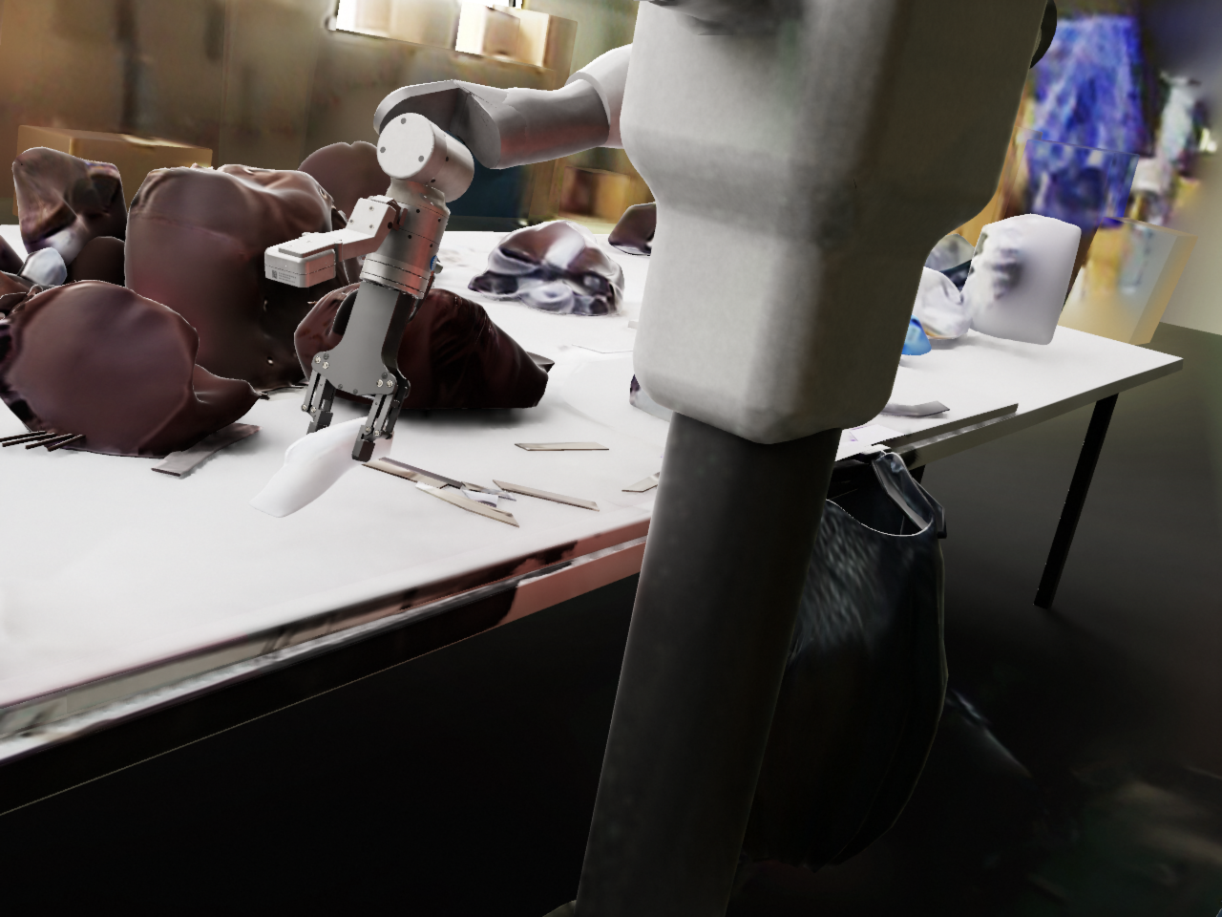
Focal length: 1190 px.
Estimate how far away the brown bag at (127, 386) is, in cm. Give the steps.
Real span: about 15.7 cm
Edges: (116, 456), (143, 297)
Apparent span = sqrt((143 - 116)^2 + (456 - 297)^2) = 161 px
Depth = focal length * real span / apparent span = 1190 * 15.7 / 161 = 116.0 cm
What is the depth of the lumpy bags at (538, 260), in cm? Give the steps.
Real span: about 27.0 cm
Edges: (493, 248), (624, 285)
Apparent span = sqrt((624 - 493)^2 + (285 - 248)^2) = 136 px
Depth = focal length * real span / apparent span = 1190 * 27.0 / 136 = 236.2 cm
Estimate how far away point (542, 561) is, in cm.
105.2
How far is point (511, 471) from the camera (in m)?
1.235
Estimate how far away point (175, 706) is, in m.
0.751
